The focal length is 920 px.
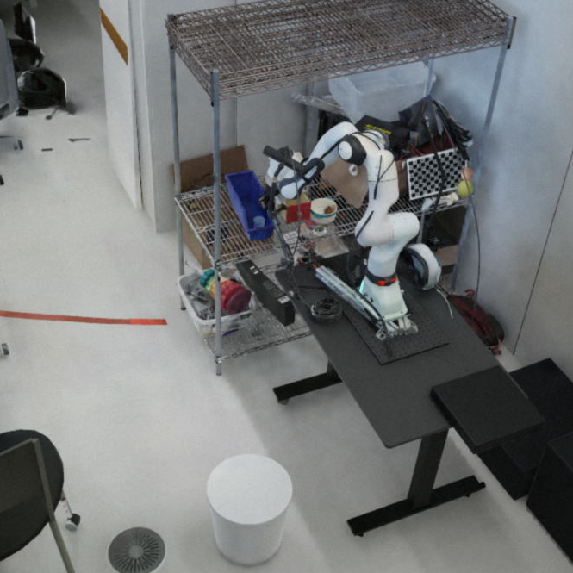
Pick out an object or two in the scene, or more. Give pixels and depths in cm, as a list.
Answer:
- rainbow coloured toy (245,295): 437.7 cm
- white cylinder (231,489): 356.4 cm
- flat black box (484,418): 328.9 cm

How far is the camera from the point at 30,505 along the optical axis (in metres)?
3.122

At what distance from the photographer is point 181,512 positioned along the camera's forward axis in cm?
386.7

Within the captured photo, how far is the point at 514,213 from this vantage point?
4332 mm

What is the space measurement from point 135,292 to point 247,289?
786 millimetres

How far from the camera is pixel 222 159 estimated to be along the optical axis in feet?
16.678

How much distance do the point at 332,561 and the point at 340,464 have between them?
0.493 metres

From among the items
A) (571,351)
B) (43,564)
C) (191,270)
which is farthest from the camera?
(191,270)

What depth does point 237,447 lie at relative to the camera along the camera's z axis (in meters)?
4.136

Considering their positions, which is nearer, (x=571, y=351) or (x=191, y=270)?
(x=571, y=351)

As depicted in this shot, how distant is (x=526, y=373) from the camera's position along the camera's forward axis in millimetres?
4277

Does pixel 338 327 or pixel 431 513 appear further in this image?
pixel 431 513

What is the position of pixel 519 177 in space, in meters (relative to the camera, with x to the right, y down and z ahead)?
(1.063, -0.500, 4.231)

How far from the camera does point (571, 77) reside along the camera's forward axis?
3743mm

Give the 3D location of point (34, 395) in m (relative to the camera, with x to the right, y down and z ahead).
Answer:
(-1.178, 0.513, 4.313)

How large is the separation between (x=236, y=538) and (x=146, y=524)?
1.539ft

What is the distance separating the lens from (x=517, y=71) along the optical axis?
4054 millimetres

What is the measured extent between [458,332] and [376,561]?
98.4cm
